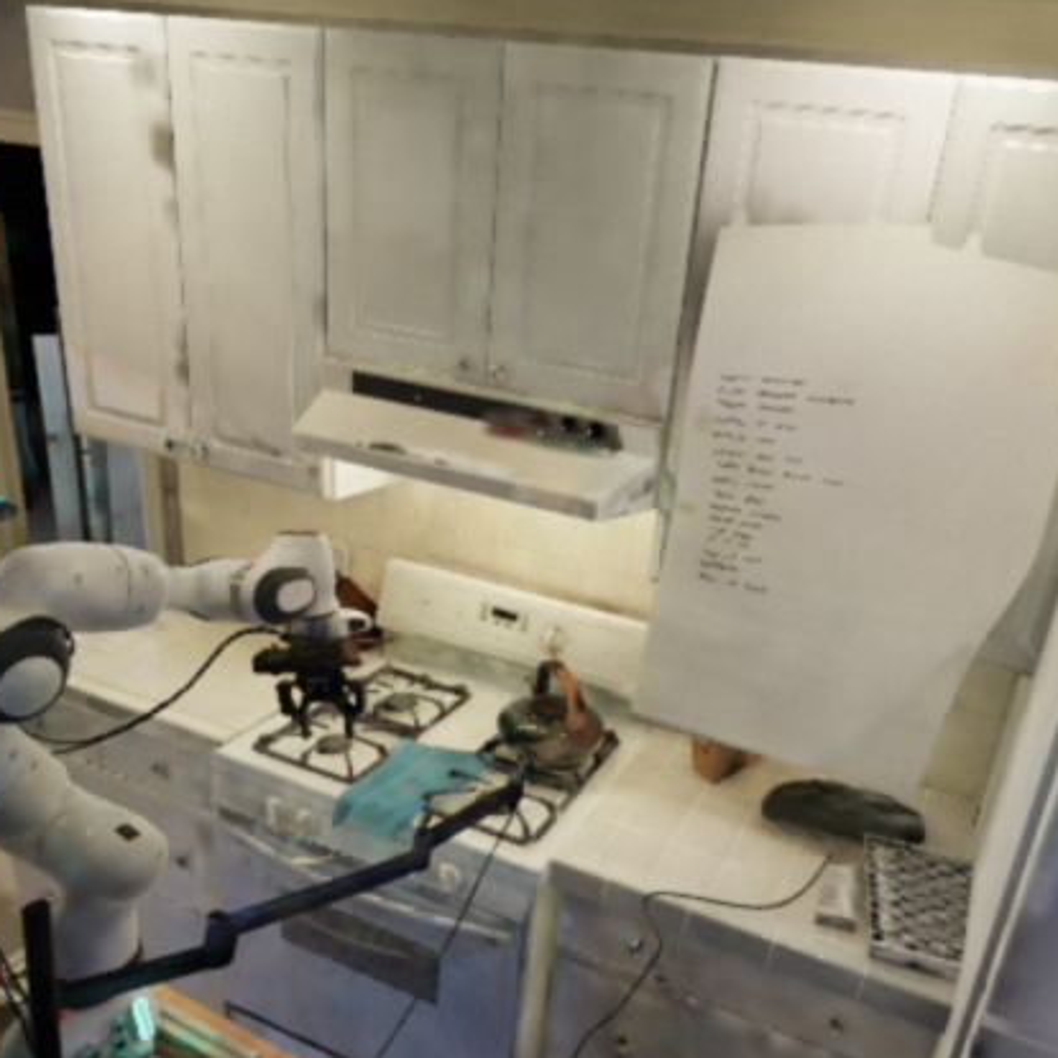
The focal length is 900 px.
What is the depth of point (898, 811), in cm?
185.6
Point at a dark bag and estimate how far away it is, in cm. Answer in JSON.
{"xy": [842, 808], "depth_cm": 183.3}
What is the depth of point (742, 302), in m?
1.53
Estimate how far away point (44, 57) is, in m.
1.90
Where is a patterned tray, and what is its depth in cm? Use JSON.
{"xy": [928, 931], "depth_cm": 154.5}
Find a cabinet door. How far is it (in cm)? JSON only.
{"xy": [274, 100], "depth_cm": 174.1}
